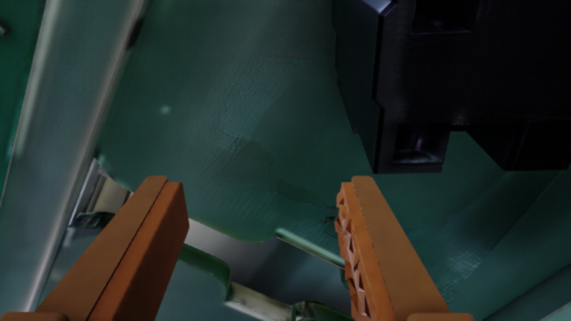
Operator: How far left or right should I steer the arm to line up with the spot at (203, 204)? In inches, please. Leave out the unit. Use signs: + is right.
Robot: -2.4
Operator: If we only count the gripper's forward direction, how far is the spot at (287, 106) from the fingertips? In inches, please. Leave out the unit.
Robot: 6.5
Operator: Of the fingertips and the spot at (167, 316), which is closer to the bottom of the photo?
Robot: the spot at (167, 316)
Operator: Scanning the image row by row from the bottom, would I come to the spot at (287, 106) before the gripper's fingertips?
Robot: no
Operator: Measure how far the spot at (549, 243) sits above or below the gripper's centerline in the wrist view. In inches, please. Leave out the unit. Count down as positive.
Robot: 6.3
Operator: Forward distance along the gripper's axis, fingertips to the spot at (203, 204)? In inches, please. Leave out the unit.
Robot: 6.7
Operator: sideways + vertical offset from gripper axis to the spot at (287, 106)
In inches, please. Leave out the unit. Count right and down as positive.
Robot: 0.3, 1.4
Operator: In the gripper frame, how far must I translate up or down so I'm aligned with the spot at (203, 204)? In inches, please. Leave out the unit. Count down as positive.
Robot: 4.8
